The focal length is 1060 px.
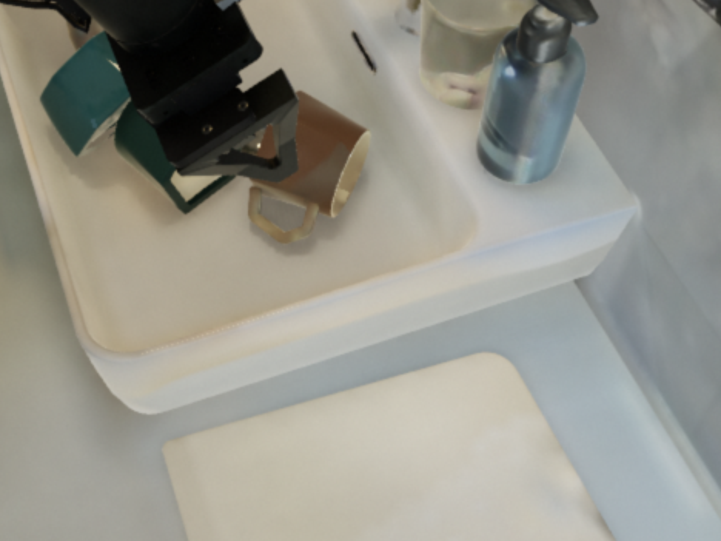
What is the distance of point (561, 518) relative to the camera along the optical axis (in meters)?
0.78

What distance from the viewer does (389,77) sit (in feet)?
2.94

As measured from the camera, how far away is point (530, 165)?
2.601ft

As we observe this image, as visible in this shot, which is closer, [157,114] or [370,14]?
[157,114]

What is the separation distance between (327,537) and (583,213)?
12.07 inches

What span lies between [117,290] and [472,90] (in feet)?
1.05

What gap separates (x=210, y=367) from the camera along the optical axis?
768 millimetres

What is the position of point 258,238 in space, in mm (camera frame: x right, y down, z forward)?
(-85, -27, 888)

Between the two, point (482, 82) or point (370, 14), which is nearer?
point (482, 82)

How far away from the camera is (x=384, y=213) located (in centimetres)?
90.5

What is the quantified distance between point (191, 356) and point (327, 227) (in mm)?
204

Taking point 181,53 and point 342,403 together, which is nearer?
point 181,53

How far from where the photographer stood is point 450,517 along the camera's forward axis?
0.78 meters

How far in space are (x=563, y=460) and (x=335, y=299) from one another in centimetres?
22.1

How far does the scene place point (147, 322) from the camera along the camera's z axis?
2.721ft

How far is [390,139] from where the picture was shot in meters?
0.92

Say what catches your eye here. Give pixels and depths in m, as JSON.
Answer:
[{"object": "blue soap dispenser", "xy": [547, 99], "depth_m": 0.736}, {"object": "brown mug", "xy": [338, 142], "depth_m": 0.845}]

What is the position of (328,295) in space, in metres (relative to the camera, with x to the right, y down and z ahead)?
(-0.022, 0.017, 0.750)
